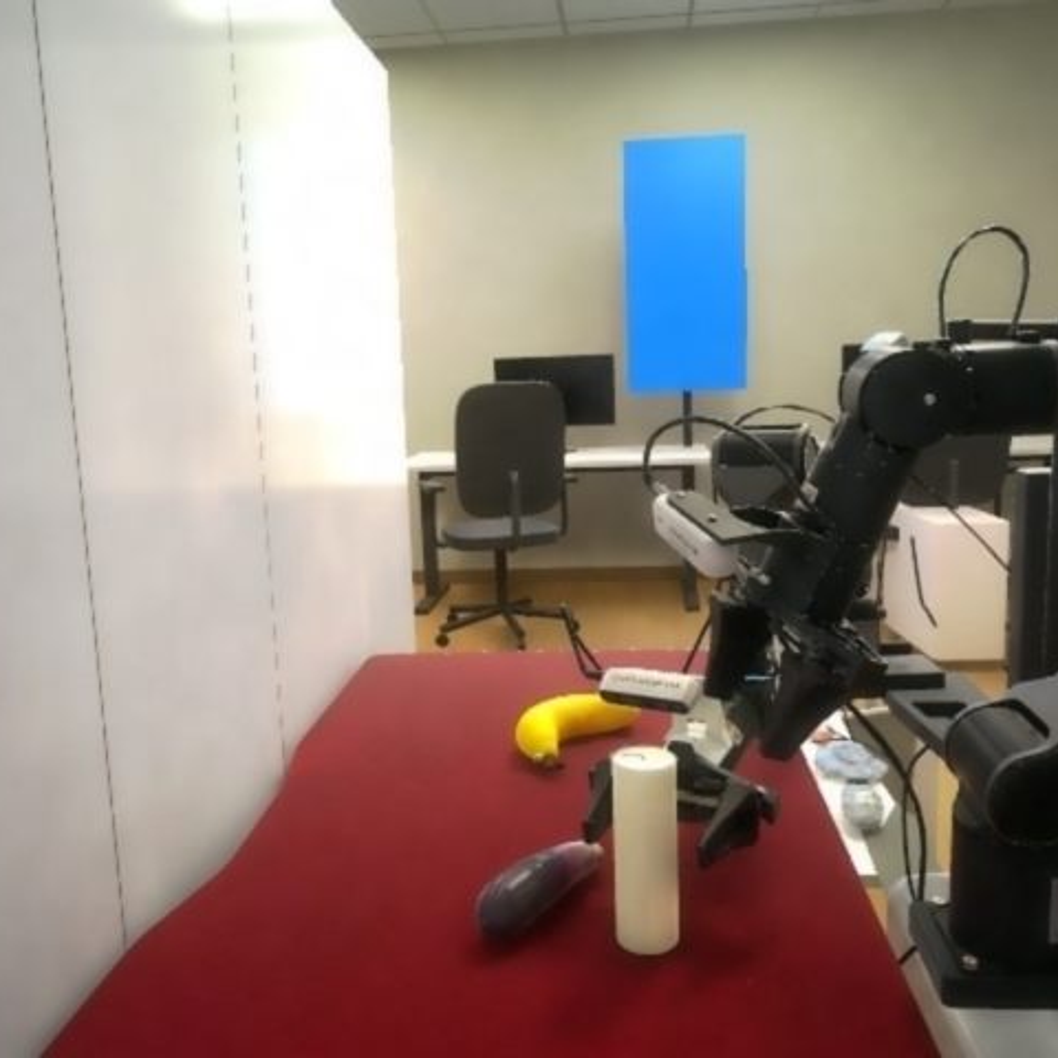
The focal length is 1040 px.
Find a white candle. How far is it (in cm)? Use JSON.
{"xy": [633, 803], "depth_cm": 78.3}
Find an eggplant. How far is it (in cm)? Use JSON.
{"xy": [519, 882], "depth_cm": 83.0}
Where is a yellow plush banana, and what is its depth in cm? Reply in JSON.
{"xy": [583, 710], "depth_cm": 125.3}
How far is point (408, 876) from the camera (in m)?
0.94
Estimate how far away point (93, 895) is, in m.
0.80
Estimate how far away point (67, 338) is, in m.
0.78
